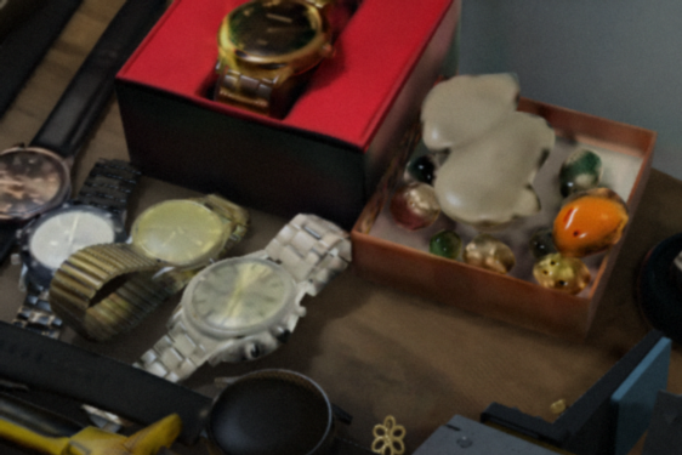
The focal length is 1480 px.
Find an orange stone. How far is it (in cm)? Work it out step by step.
Pixel: (608, 212)
Edge pixels: (560, 254), (619, 195)
Size in the image = sqrt((619 - 560)^2 + (254 - 195)^2) = 83 px
Real size ≈ 3.2 cm
Distance from the camera = focal length * real size / size in the image = 1480 * 3.2 / 83 = 57.1 cm
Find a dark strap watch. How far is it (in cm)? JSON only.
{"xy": [256, 443], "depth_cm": 49.9}
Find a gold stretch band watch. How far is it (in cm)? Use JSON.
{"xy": [194, 243], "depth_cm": 55.6}
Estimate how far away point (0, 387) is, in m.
0.528
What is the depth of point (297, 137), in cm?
54.6
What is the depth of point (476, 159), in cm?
54.5
